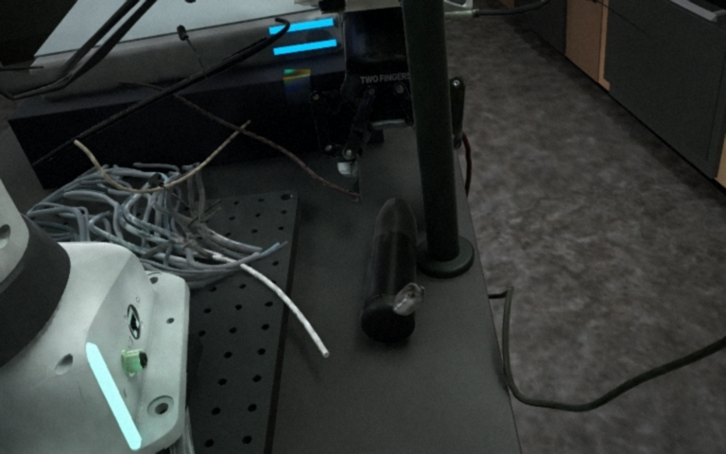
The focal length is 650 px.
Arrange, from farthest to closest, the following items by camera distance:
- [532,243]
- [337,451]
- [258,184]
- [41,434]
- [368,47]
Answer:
1. [532,243]
2. [258,184]
3. [368,47]
4. [337,451]
5. [41,434]

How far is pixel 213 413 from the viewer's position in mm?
449

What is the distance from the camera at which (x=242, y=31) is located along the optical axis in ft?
2.29

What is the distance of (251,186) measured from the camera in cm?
70.2

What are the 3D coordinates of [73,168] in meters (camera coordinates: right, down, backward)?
(-0.329, -0.066, -0.743)

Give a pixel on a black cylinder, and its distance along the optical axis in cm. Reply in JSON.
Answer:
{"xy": [380, 318], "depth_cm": 47.6}

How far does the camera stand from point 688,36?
194.1cm

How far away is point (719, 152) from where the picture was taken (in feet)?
6.40

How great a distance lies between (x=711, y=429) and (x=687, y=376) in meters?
0.15

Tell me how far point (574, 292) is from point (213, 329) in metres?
1.54

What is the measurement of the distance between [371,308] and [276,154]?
1.044 feet

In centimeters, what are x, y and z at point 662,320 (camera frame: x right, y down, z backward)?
(79.3, 24.7, -173.3)

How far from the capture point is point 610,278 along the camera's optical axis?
1.89 meters

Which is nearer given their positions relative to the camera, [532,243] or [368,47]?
[368,47]

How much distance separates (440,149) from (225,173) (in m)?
0.33

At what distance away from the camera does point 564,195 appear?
2247 mm

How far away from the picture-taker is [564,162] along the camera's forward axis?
2412 millimetres

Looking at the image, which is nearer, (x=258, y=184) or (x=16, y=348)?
(x=16, y=348)
